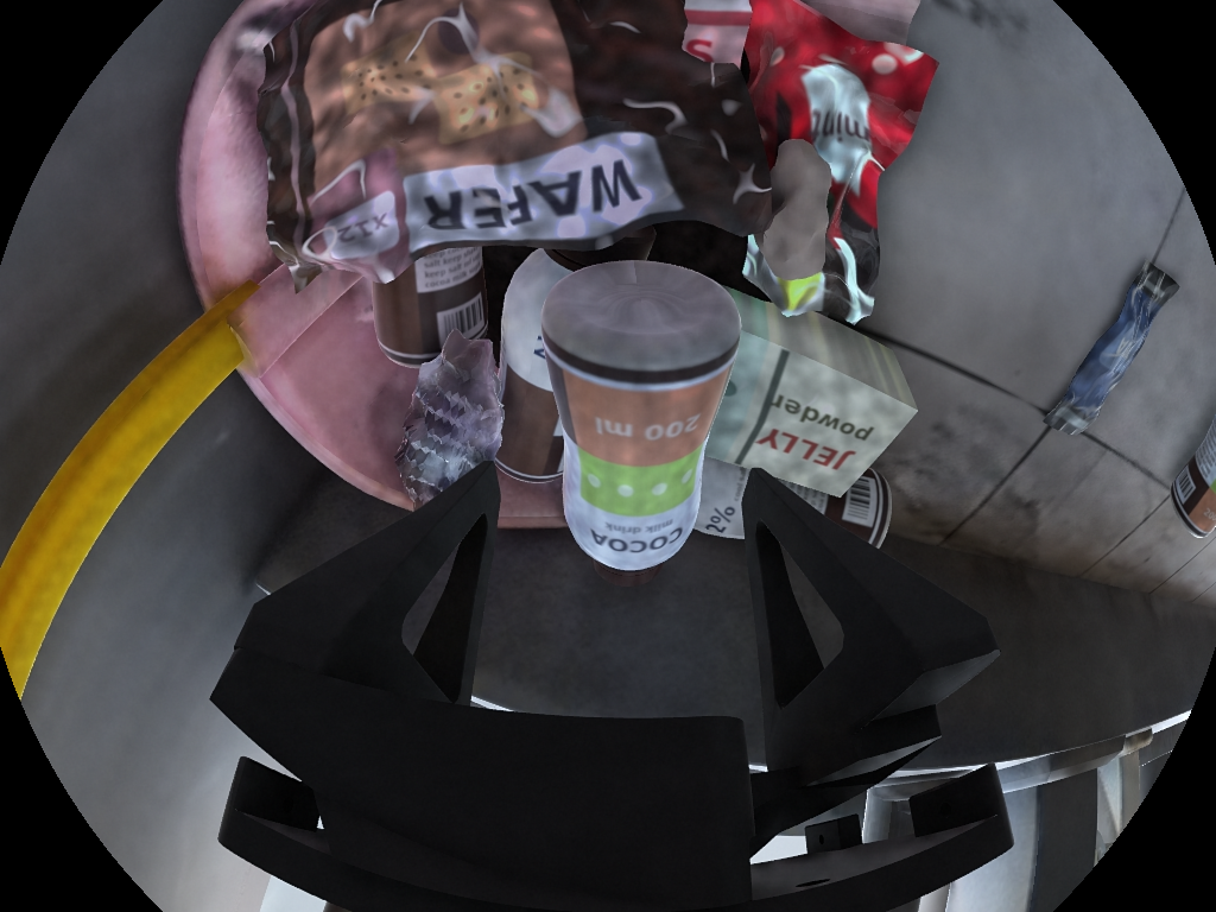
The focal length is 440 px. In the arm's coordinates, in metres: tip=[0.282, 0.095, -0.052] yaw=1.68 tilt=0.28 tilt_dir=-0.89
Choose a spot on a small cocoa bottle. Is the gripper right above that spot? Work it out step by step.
Small cocoa bottle: at (620, 479)
Spot straight below the gripper: (627, 466)
Gap right in the picture ≈ -0.002 m
Gap up in the picture ≈ -0.007 m
Picture right, in the arm's axes = (cos(yaw), sin(yaw)) = (cos(1.68), sin(1.68)) = (-0.109, 0.994)
Picture up, in the arm's axes = (-sin(yaw), cos(yaw)) = (-0.994, -0.109)
Move = gap right * picture right + gap up * picture up = -0.002 * (-0.109, 0.994) + (-0.007) * (-0.994, -0.109) = (0.007, -0.001) m
Goal = tip + move = (0.282, 0.095) + (0.007, -0.001) = (0.289, 0.094) m
Length of the move = sqrt(0.007^2 + (-0.001)^2) = 0.007 m
Lined up (within 0.02 m)? 0.007 < 0.02, so yes
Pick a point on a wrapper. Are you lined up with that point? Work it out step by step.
Wrapper: at (724, 36)
Spot straight below the gripper: (627, 466)
Gap right in the picture ≈ 0.010 m
Gap up in the picture ≈ 0.115 m
Picture right, in the arm's axes = (cos(yaw), sin(yaw)) = (cos(1.68), sin(1.68)) = (-0.109, 0.994)
Picture up, in the arm's axes = (-sin(yaw), cos(yaw)) = (-0.994, -0.109)
Move = gap right * picture right + gap up * picture up = 0.010 * (-0.109, 0.994) + 0.115 * (-0.994, -0.109) = (-0.115, -0.003) m
Goal = tip + move = (0.282, 0.095) + (-0.115, -0.003) = (0.167, 0.092) m
Length of the move = sqrt((-0.115)^2 + (-0.003)^2) = 0.115 m
Lined up (within 0.02 m)? 0.115 >= 0.02, so no
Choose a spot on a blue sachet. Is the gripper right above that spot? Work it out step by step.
Blue sachet: at (1076, 415)
Spot straight below the gripper: (627, 466)
Gap right in the picture ≈ 0.232 m
Gap up in the picture ≈ 0.009 m
Picture right, in the arm's axes = (cos(yaw), sin(yaw)) = (cos(1.68), sin(1.68)) = (-0.109, 0.994)
Picture up, in the arm's axes = (-sin(yaw), cos(yaw)) = (-0.994, -0.109)
Move = gap right * picture right + gap up * picture up = 0.232 * (-0.109, 0.994) + 0.009 * (-0.994, -0.109) = (-0.034, 0.230) m
Goal = tip + move = (0.282, 0.095) + (-0.034, 0.230) = (0.248, 0.325) m
Length of the move = sqrt((-0.034)^2 + 0.230^2) = 0.232 m
Lined up (within 0.02 m)? 0.232 >= 0.02, so no
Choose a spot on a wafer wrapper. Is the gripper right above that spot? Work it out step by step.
Wafer wrapper: at (382, 87)
Spot straight below the gripper: (627, 466)
Gap right in the picture ≈ -0.079 m
Gap up in the picture ≈ 0.102 m
Picture right, in the arm's axes = (cos(yaw), sin(yaw)) = (cos(1.68), sin(1.68)) = (-0.109, 0.994)
Picture up, in the arm's axes = (-sin(yaw), cos(yaw)) = (-0.994, -0.109)
Move = gap right * picture right + gap up * picture up = -0.079 * (-0.109, 0.994) + 0.102 * (-0.994, -0.109) = (-0.093, -0.090) m
Goal = tip + move = (0.282, 0.095) + (-0.093, -0.090) = (0.189, 0.005) m
Length of the move = sqrt((-0.093)^2 + (-0.090)^2) = 0.129 m
Lined up (within 0.02 m)? 0.129 >= 0.02, so no
